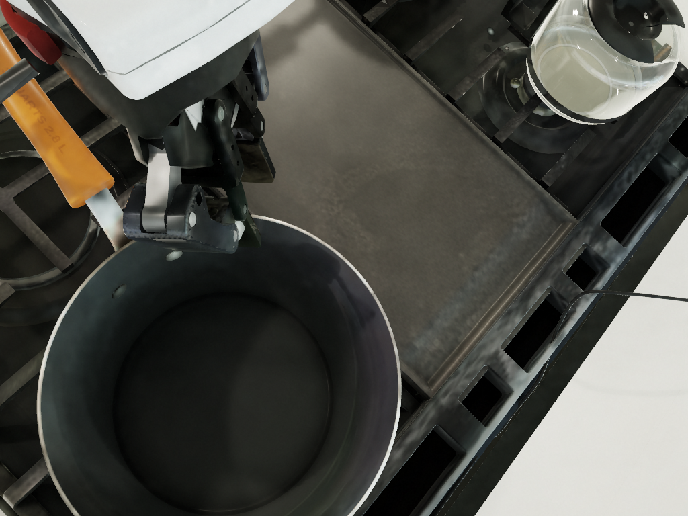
**Question:** depth of the black stove grate seen at column 38, row 240
I need it in cm.
**Answer:** 44.4 centimetres

**Question:** Please tell me the depth of point column 230, row 215 as seen from the camera. I need it in cm.
**Answer:** 28.3 centimetres

**Question:** point column 402, row 130 vs point column 588, row 147, which is further away
**Answer:** point column 588, row 147

**Question:** What is the distance between the camera and the glass coffee carafe seen at column 582, row 80? I need it in cm.
**Answer:** 52.1 centimetres

**Question:** How far from the glass coffee carafe seen at column 582, row 80 is point column 544, row 229? I need it in cm.
**Answer:** 13.6 centimetres

**Question:** Looking at this photo, is point column 544, row 229 farther from the camera than point column 255, row 9?
**Answer:** yes

**Question:** Could you tell me how far apart the thin black power cable seen at column 668, row 297 and the black stove grate seen at column 38, row 240 really are? I need it in cm.
**Answer:** 51.7 centimetres

